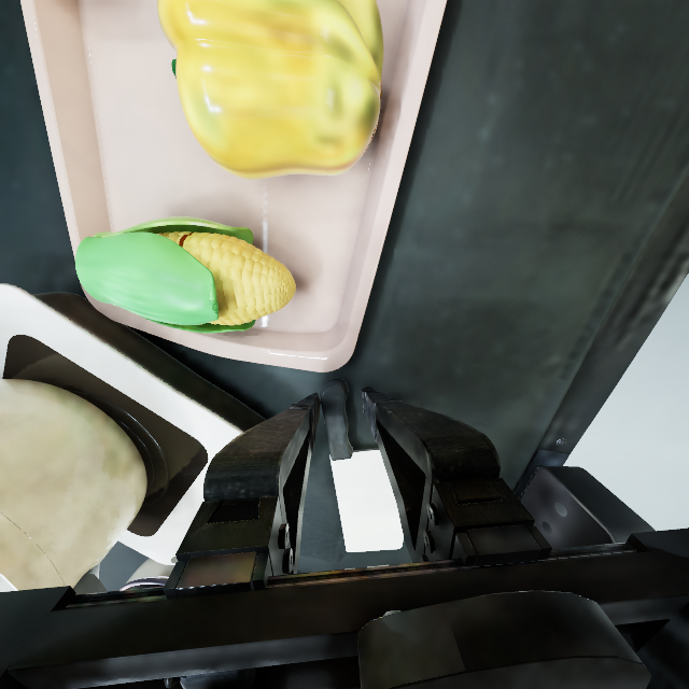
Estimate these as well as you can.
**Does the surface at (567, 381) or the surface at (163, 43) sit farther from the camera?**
Farther: the surface at (567, 381)

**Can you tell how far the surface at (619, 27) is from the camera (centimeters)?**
I'd say 8.1 centimeters.

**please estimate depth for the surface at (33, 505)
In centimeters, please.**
8.7 centimeters.

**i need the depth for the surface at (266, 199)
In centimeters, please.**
That's 11.0 centimeters.

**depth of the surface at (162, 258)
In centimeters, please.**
About 8.2 centimeters from the camera.

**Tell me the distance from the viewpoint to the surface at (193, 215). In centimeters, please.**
Looks like 11.6 centimeters.

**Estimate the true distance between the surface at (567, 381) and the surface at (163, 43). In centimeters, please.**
Best guess: 24.1 centimeters.

